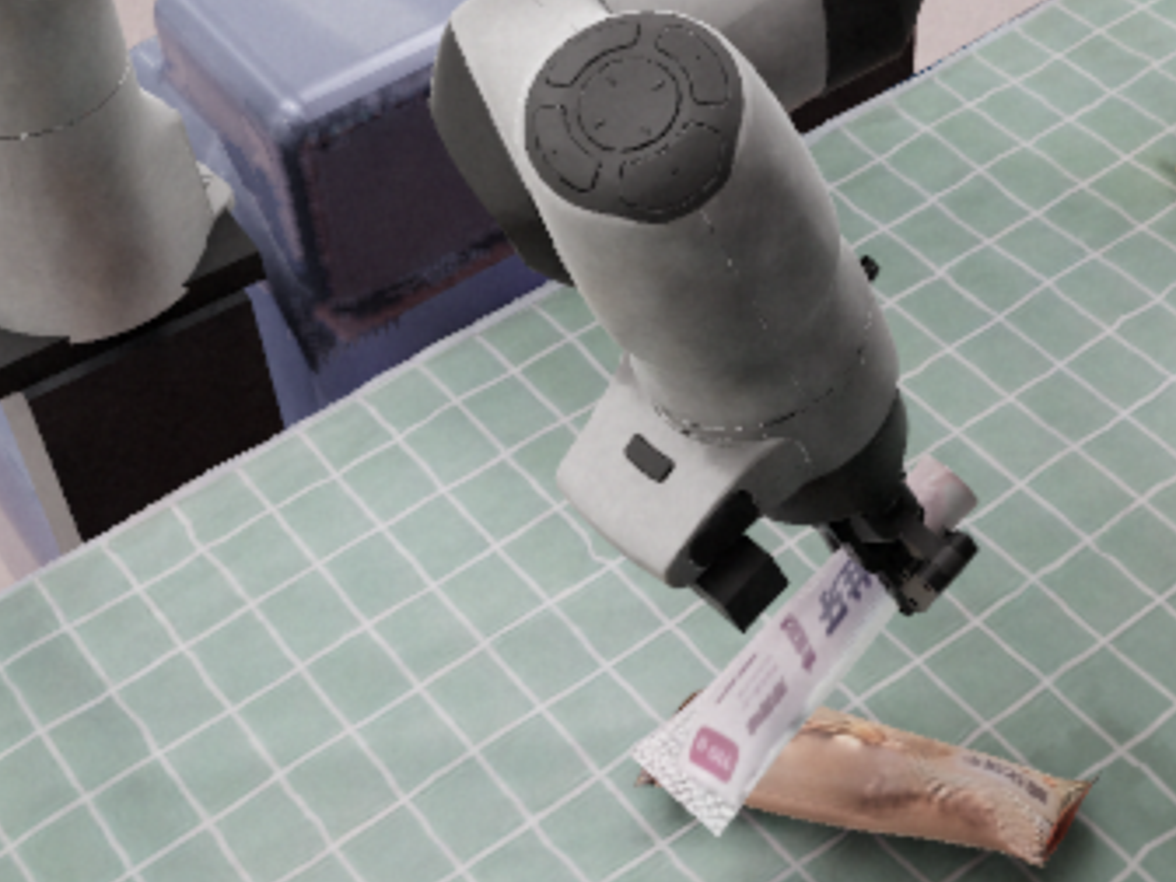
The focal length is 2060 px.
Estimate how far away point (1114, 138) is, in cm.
127.8
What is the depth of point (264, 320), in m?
1.44
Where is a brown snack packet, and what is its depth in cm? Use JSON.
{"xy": [876, 775], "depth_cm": 92.7}
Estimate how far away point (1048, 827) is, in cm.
91.2
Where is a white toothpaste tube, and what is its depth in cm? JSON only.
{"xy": [803, 635], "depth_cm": 87.4}
